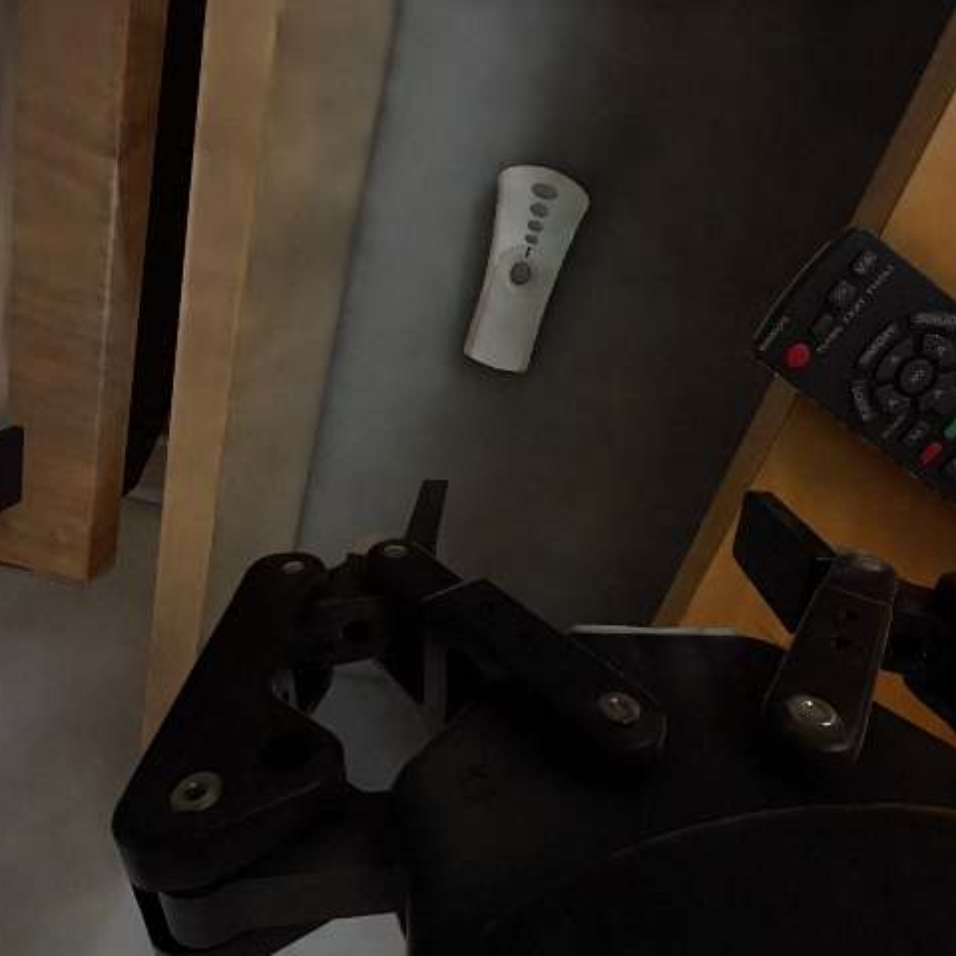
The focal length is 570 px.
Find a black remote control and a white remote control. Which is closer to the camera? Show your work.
Black remote control: pixel (887, 323), depth ≈ 18.1 cm
White remote control: pixel (514, 277), depth ≈ 38.0 cm
Compare the depths: 18.1 < 38.0
Closer to the camera: black remote control
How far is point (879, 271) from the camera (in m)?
0.17
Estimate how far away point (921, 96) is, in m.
0.19
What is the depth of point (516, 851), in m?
0.06
